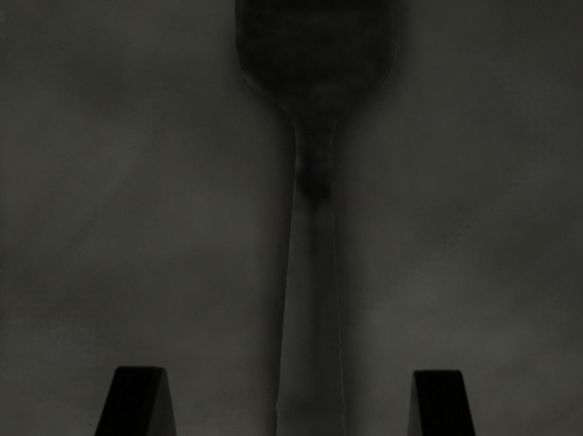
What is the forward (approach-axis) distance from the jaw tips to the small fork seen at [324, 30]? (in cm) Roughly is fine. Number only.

5

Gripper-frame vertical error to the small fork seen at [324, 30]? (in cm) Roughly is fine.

up 4

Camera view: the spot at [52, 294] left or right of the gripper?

left

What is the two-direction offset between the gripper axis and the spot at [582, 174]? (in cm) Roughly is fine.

right 6, up 1

